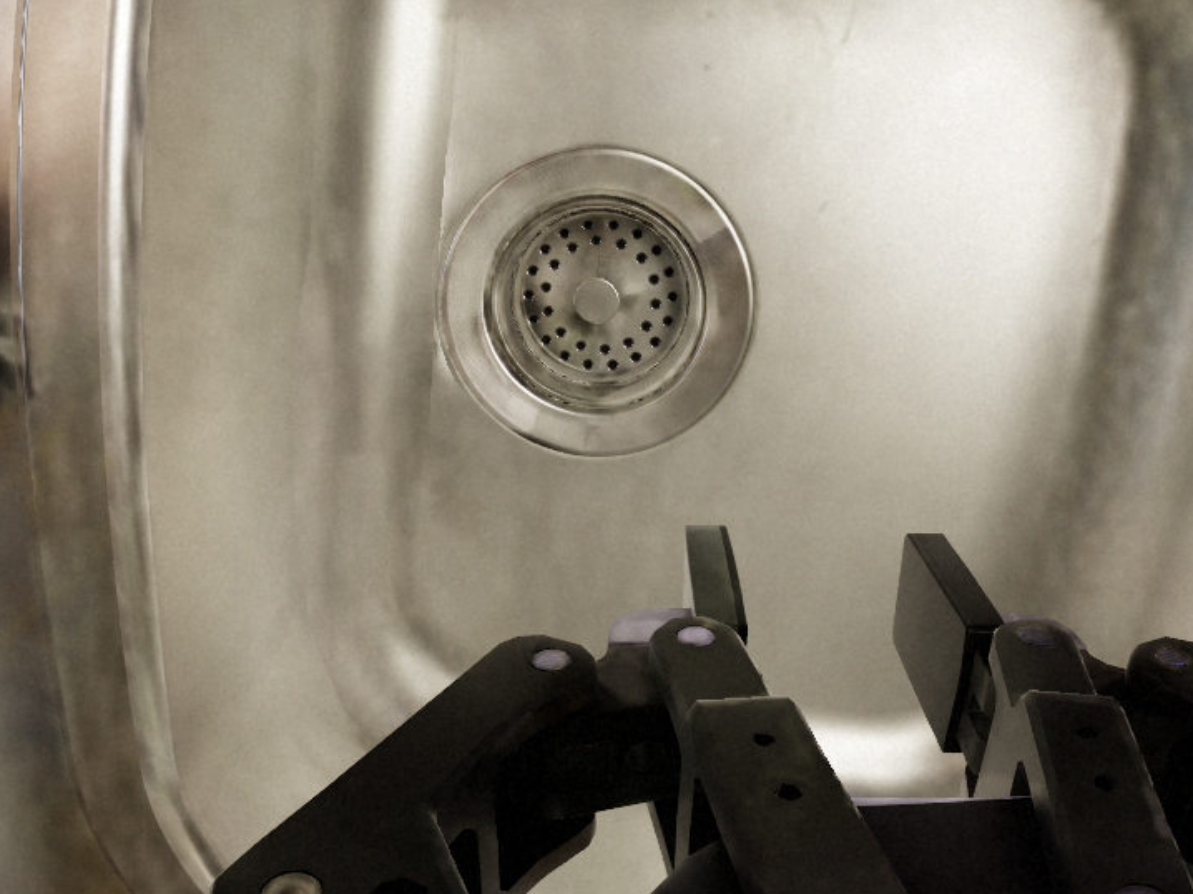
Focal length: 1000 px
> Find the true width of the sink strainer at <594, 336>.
0.080 m
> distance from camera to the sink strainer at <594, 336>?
0.395 m
